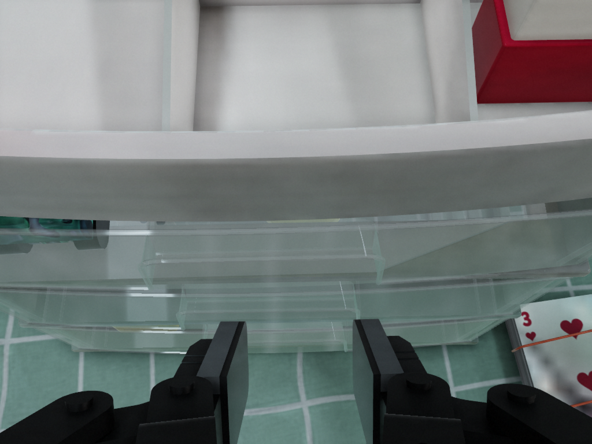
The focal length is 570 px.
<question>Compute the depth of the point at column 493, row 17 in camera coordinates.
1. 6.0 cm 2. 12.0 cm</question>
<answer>2.</answer>
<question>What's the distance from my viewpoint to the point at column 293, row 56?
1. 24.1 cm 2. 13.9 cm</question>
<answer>2.</answer>
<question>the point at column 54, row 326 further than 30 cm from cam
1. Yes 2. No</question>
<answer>2.</answer>
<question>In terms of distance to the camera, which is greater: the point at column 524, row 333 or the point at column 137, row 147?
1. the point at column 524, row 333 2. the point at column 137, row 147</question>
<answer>1.</answer>
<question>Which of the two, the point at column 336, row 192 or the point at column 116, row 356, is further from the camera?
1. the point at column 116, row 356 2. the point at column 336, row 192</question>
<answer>1.</answer>
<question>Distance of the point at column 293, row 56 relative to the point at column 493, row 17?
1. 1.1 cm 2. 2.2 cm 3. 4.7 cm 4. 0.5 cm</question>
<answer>3.</answer>
